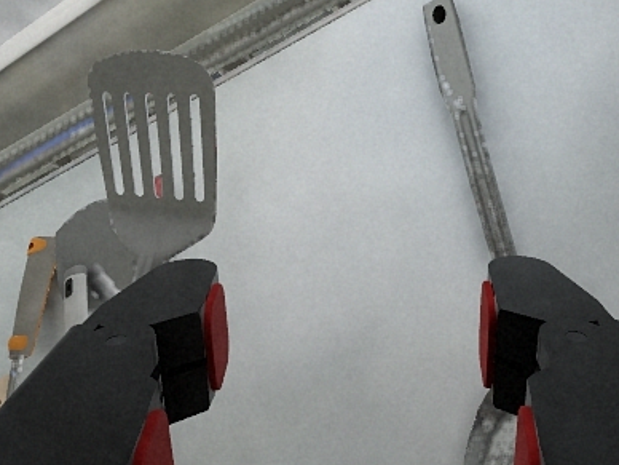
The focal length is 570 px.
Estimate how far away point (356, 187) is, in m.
0.385
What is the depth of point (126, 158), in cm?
30.6
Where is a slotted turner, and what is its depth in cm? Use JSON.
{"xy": [149, 214], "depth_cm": 31.0}
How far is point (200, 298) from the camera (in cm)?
19.4
